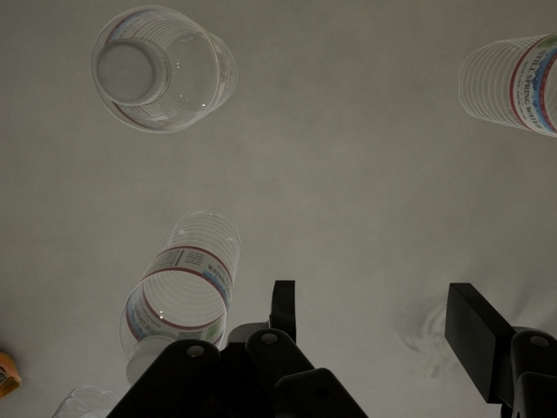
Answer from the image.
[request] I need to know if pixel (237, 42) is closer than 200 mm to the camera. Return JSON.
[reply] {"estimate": false}
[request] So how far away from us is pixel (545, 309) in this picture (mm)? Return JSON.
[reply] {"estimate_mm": 443}
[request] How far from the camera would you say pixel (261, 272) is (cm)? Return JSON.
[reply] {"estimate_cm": 43.0}
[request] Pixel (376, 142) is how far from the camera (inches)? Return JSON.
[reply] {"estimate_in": 15.6}
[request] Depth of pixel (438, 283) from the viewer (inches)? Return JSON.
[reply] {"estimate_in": 17.1}
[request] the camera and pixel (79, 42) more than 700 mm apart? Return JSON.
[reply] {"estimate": false}
